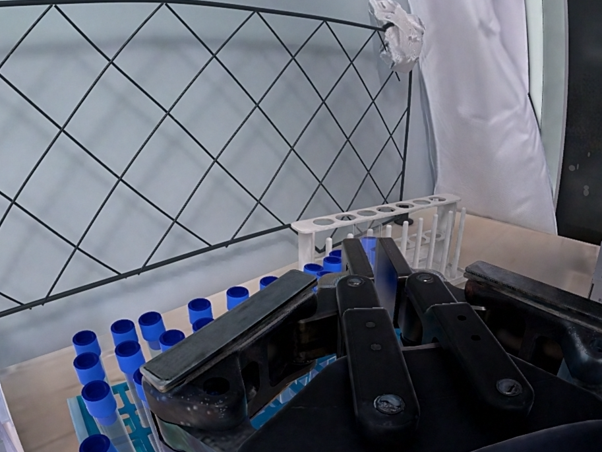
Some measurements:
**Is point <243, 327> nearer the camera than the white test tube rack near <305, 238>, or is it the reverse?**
point <243, 327>

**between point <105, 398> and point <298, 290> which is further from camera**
point <105, 398>

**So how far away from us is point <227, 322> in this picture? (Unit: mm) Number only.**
99

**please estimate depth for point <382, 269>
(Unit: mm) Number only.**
157

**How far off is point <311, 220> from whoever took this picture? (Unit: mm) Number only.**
399

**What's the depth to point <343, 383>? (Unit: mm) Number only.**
86

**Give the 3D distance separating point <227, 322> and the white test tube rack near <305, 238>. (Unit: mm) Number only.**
293

